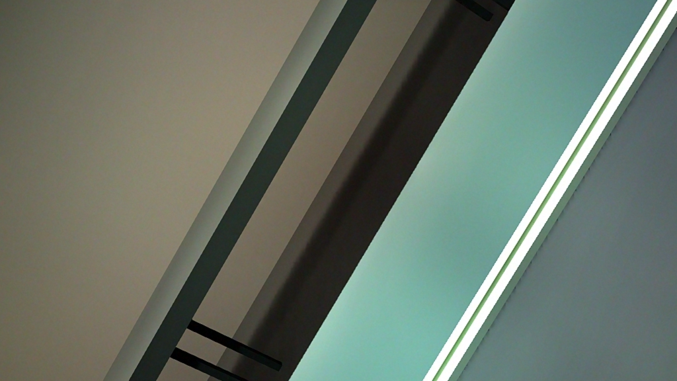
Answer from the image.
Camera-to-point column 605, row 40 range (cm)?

approximately 64.8 centimeters

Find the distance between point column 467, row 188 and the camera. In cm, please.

approximately 76.1 centimeters

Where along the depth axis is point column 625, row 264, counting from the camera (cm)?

approximately 47.3 centimeters

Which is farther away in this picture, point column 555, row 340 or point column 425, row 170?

point column 425, row 170

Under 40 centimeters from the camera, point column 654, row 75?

nope

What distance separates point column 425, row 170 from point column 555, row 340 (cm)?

approximately 43.6 centimeters

